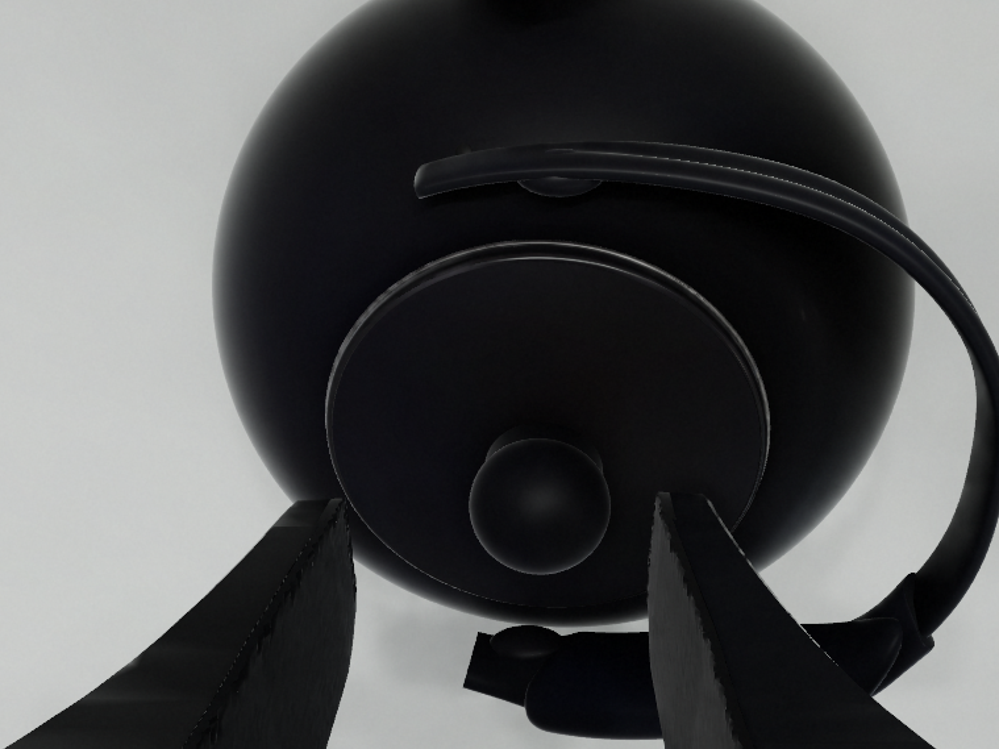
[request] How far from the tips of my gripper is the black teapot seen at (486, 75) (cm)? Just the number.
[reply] 6.9
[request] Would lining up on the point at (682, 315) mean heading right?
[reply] yes
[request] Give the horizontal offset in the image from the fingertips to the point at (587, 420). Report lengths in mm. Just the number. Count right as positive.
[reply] +12
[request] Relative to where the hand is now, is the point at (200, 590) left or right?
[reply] left
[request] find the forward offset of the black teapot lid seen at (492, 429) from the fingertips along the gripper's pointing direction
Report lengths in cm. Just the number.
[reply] 2.7
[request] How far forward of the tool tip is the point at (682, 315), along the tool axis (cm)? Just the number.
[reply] 2.7
